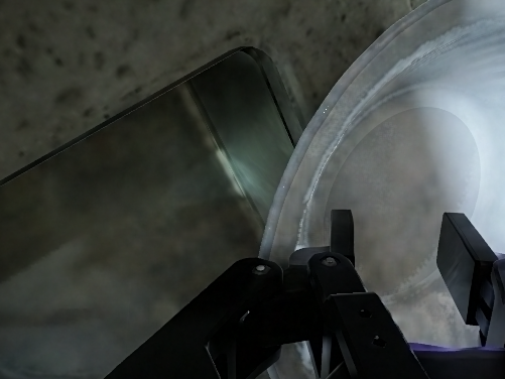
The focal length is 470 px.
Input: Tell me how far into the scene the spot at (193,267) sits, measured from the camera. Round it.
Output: 35 centimeters.
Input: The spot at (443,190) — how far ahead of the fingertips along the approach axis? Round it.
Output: 5 centimeters.
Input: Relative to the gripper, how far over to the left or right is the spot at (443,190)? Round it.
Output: 3 centimeters right.
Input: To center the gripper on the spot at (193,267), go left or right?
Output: Left.
